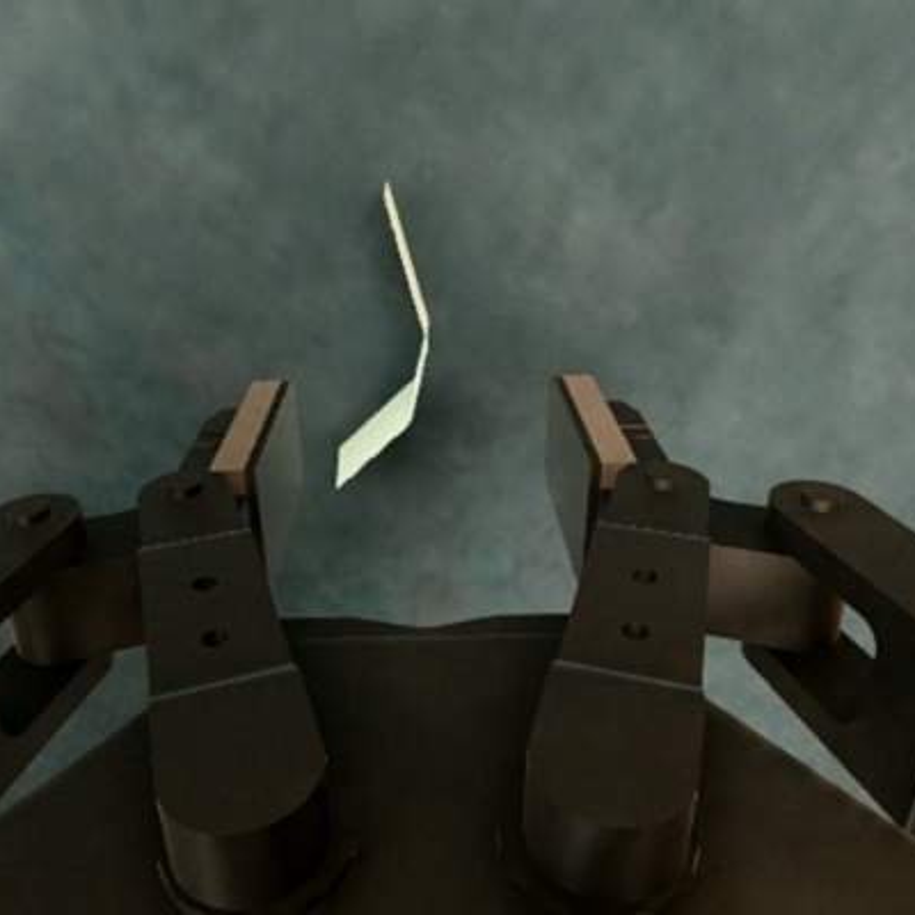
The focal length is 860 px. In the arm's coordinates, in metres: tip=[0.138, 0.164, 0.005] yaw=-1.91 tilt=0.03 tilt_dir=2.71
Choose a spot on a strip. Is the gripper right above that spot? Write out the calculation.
Strip: at (351, 460)
Where the gripper would land: (421, 327)
Gap right in the picture ≈ -0.018 m
Gap up in the picture ≈ -0.029 m
Picture right, in the arm's axes = (cos(yaw), sin(yaw)) = (cos(-1.91), sin(-1.91)) = (-0.333, -0.943)
Picture up, in the arm's axes = (-sin(yaw), cos(yaw)) = (0.943, -0.333)
Move = gap right * picture right + gap up * picture up = -0.018 * (-0.333, -0.943) + (-0.029) * (0.943, -0.333) = (-0.021, 0.027) m
New position = tip + move = (0.138, 0.164) + (-0.021, 0.027) = (0.117, 0.191) m
Length of the move = sqrt((-0.021)^2 + 0.027^2) = 0.034 m
Lined up (within 0.02 m)? 0.034 >= 0.02, so no
